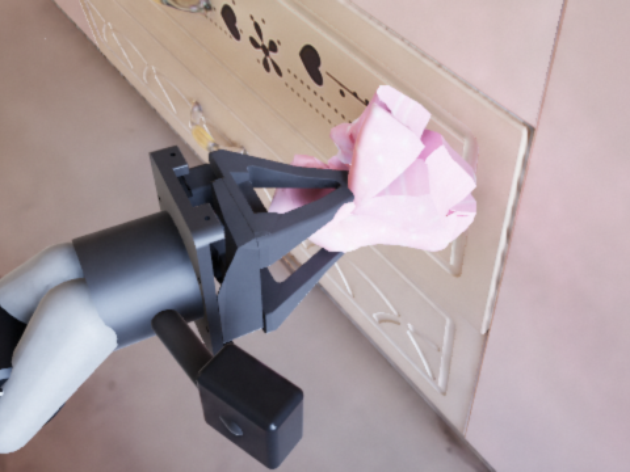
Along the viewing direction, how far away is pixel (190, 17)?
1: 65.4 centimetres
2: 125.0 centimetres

1

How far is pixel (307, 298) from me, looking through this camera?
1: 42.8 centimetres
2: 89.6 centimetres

2

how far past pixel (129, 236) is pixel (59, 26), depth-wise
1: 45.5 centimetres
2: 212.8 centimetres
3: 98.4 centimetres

3

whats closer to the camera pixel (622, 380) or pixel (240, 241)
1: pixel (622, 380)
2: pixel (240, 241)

2

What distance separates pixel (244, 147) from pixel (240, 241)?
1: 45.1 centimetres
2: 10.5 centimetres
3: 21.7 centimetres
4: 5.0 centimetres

1

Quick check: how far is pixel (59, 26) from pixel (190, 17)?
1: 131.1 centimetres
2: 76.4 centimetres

2

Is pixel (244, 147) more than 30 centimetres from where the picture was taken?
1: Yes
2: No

1

